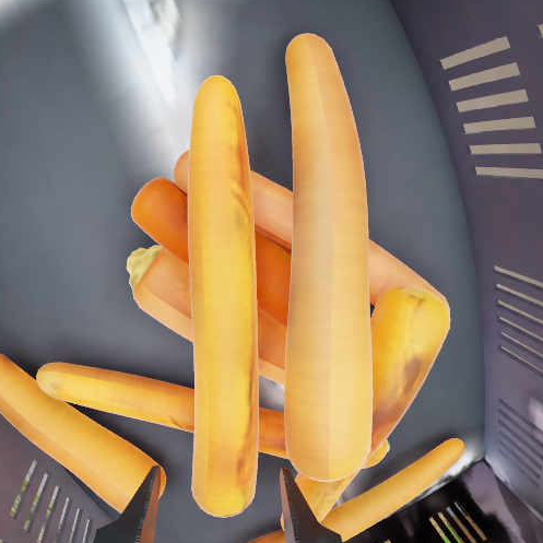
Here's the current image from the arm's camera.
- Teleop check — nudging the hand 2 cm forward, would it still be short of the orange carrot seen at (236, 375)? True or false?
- True
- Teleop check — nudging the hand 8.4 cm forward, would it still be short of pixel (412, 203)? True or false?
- True
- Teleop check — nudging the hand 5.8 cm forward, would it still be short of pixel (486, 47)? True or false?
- True
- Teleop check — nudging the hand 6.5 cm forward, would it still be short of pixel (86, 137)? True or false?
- True
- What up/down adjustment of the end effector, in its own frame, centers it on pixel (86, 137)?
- It's 11.2 cm up.
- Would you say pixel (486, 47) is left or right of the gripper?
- Should be right.
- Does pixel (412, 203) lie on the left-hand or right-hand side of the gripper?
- Right for pixel (412, 203).
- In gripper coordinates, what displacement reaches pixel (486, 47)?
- It's 15.4 cm right, 17.6 cm up and 10.0 cm forward.
